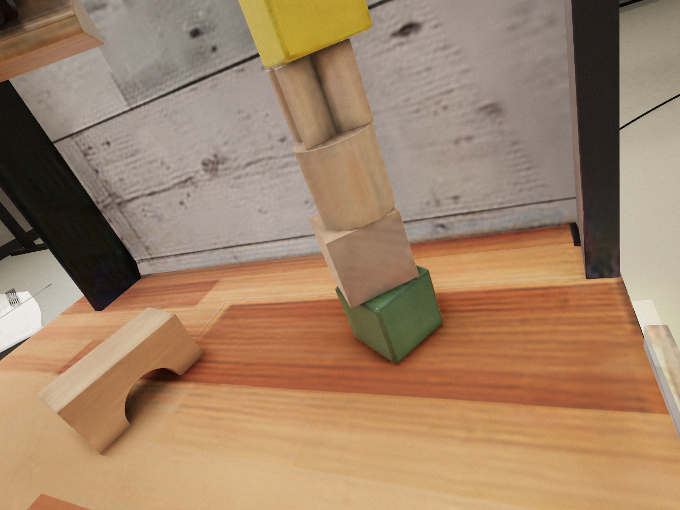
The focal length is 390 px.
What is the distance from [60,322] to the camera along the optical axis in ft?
1.04

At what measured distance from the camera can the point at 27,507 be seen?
0.16m

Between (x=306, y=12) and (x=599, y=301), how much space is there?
143 mm

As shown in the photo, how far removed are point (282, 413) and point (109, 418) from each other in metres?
0.08

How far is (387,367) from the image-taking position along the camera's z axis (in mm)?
157

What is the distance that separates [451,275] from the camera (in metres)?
0.19

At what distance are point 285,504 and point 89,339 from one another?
0.715 ft

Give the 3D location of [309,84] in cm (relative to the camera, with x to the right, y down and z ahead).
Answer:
(-0.9, -5.2, 11.8)

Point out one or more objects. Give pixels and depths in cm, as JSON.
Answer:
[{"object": "plain wooden cube", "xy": [365, 250], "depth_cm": 13.9}, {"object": "green block", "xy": [392, 323], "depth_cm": 14.8}, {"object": "grooved wooden block", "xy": [323, 77], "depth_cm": 12.0}, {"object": "plain wooden cylinder", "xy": [358, 166], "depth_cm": 12.6}]

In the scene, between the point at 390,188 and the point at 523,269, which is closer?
the point at 390,188

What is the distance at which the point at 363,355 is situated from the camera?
167 mm

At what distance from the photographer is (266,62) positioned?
0.13 m

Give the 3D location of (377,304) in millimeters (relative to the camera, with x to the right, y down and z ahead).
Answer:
(14, 18, 145)

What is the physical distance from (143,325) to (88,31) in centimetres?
12.9

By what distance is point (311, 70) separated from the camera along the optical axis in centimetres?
11.8

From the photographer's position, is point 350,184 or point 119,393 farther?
point 119,393

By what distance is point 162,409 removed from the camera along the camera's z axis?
0.598ft

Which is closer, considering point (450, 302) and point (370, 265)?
point (370, 265)
